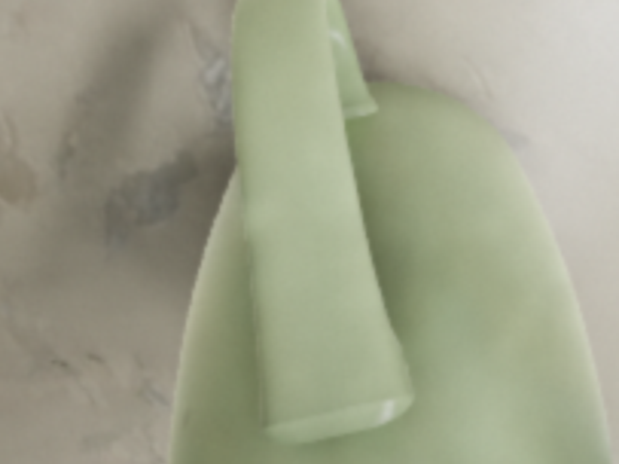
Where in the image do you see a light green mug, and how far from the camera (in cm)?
[379, 325], 8.0 cm

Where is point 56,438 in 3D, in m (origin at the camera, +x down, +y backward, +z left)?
(0.068, -0.229, 0.082)

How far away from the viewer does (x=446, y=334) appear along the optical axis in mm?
84

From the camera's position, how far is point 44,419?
225 millimetres

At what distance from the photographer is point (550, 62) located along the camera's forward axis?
0.15m

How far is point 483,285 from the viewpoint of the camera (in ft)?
0.30

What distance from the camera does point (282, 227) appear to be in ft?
0.28

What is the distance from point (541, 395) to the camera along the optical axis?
83 mm

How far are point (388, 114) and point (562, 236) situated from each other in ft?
0.24

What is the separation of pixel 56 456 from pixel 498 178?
0.613ft

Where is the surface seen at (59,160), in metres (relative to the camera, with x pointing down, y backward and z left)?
(-0.019, -0.173, 0.063)

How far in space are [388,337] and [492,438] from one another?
18 mm

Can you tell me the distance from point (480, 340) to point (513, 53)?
0.09m

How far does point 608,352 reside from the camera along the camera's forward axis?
0.20 meters

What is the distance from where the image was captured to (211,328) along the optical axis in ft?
0.34
